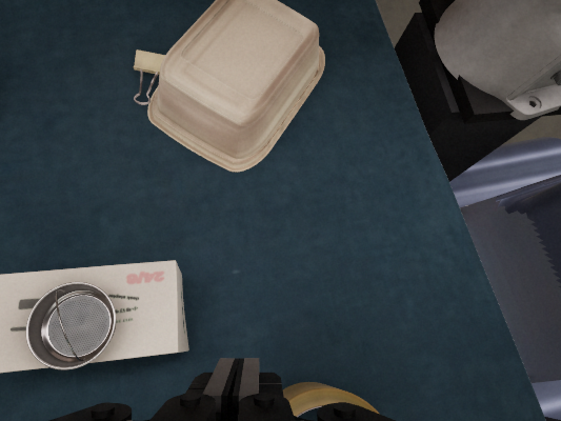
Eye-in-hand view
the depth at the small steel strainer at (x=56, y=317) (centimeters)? 24.0
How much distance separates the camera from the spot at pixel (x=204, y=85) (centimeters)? 32.5
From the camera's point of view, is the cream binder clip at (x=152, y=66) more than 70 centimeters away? no
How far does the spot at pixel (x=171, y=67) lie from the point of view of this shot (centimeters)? 32.7
